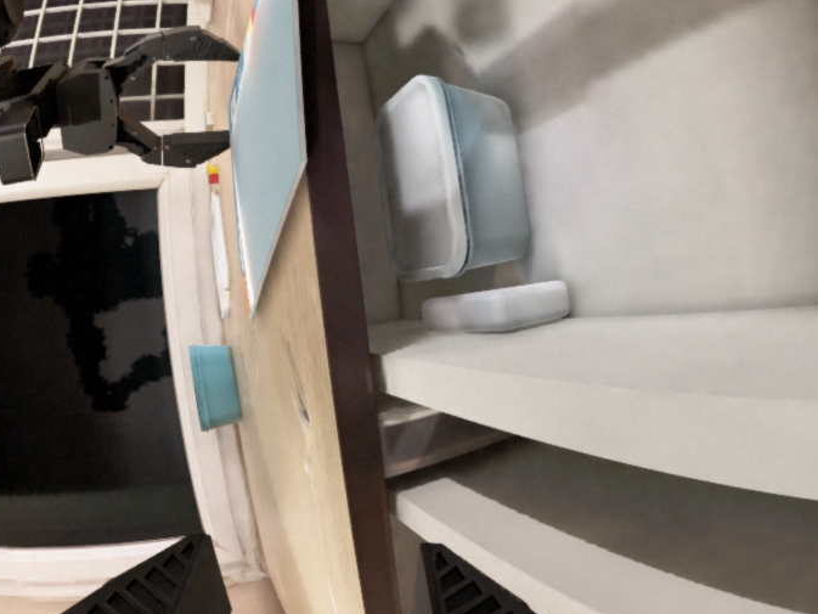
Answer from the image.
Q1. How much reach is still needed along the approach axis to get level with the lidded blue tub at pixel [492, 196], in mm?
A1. 216 millimetres.

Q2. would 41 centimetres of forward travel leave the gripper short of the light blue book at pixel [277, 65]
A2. No.

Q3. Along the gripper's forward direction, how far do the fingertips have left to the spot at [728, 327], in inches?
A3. 2.3 inches.

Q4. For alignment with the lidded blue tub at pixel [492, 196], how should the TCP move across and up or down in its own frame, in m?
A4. 0.096 metres to the right, then 0.071 metres up.

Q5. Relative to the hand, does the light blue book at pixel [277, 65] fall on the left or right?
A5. Left.

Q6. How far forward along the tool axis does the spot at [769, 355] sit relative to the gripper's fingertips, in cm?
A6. 1.3 centimetres.

